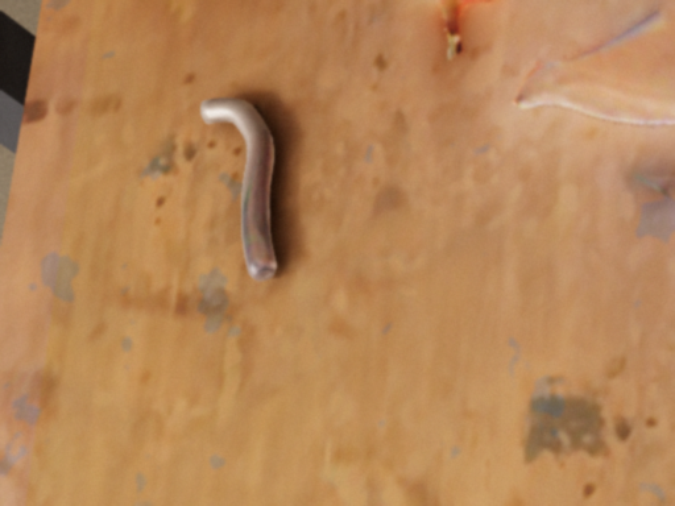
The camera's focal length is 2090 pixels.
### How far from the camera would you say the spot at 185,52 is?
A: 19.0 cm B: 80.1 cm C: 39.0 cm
B

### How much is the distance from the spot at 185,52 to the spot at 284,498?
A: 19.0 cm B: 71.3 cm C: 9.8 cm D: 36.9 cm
A

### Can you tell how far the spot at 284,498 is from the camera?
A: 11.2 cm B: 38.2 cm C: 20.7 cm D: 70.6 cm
D

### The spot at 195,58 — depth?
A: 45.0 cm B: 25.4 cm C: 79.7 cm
C

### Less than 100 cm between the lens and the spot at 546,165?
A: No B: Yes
B

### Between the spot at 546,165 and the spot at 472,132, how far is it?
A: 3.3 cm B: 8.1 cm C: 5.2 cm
A

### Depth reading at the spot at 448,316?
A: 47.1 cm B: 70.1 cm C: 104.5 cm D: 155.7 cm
B

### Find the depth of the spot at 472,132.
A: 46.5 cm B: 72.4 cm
B

